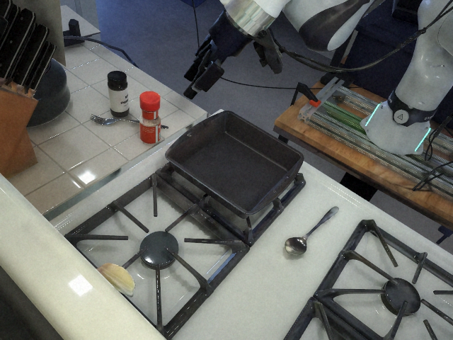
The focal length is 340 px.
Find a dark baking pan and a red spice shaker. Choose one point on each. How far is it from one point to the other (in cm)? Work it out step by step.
Dark baking pan: pixel (226, 144), depth ≈ 78.9 cm
Red spice shaker: pixel (153, 132), depth ≈ 76.6 cm
Offset across the image ≈ 16.3 cm
Depth offset = 78.9 − 76.6 = 2.3 cm
Total distance = √(offset across the image² + depth offset²) = √(16.3² + 2.3²) = 16.5 cm
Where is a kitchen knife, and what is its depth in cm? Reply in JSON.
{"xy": [27, 22], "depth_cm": 56.0}
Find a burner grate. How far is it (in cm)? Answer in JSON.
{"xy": [323, 297], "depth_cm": 59.5}
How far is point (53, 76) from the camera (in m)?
0.750
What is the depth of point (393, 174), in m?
0.950
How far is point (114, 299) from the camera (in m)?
0.292
